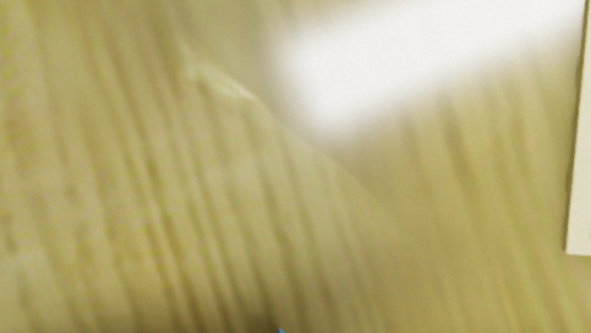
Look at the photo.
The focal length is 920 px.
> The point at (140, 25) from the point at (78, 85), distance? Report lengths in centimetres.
About 1.8 centimeters.
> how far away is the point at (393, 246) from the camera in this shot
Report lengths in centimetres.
About 19.8 centimeters.
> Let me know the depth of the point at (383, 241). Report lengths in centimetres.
About 19.8 centimeters.
